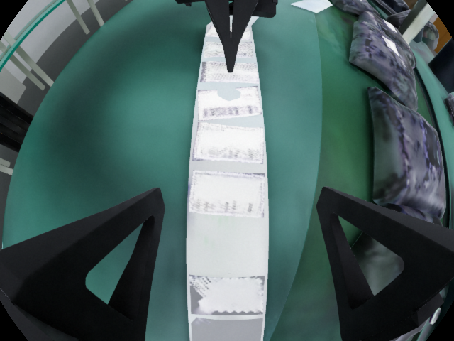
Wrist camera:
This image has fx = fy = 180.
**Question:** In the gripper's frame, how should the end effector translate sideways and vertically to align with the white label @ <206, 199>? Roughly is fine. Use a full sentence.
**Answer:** The alignment correction needed for the white label @ <206, 199> in gripper coordinates is 2 centimetres left and 3 centimetres down.

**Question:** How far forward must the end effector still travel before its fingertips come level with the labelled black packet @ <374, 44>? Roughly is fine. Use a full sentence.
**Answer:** Along the gripper's pointing direction, the labelled black packet @ <374, 44> lies ahead of the fingertips by 19 centimetres.

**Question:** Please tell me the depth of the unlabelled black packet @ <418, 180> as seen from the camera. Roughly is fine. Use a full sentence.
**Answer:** From where the picture was taken, the unlabelled black packet @ <418, 180> is about 12 centimetres away.

